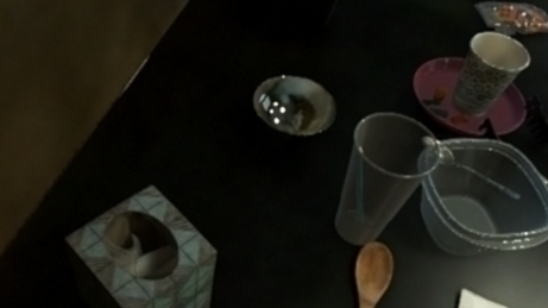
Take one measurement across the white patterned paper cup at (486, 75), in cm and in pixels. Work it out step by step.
Real size ≈ 7.8 cm
Edges: (466, 57), (503, 90)
Size in the image = √((503 − 466)² + (90 − 57)²) = 50 px
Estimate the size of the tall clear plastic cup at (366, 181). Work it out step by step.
Real size ≈ 16.8 cm
Edges: (335, 219), (417, 121)
Size in the image = √((417 − 335)² + (219 − 121)²) = 128 px
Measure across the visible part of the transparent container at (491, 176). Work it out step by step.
Real size ≈ 15.5 cm
Edges: (489, 140), (489, 253)
Size in the image = 253 − 140 = 113 px
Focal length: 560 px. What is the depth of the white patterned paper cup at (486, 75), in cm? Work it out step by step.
Distance from the camera = focal length × real size / size in the image = 560 × 7.8 / 50 = 87.4 cm
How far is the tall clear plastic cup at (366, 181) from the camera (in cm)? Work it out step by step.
Distance from the camera = focal length × real size / size in the image = 560 × 16.8 / 128 = 73.5 cm
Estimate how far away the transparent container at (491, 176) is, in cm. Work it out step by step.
Distance from the camera = focal length × real size / size in the image = 560 × 15.5 / 113 = 76.8 cm
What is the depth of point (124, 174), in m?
0.789
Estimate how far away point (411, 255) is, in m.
0.747
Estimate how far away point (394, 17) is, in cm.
109.1
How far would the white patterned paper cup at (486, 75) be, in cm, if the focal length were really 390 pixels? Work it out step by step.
Distance from the camera = focal length × real size / size in the image = 390 × 7.8 / 50 = 60.8 cm
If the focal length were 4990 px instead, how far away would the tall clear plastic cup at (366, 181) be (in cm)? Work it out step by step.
Distance from the camera = focal length × real size / size in the image = 4990 × 16.8 / 128 = 654.9 cm
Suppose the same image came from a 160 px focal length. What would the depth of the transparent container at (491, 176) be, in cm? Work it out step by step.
Distance from the camera = focal length × real size / size in the image = 160 × 15.5 / 113 = 21.9 cm
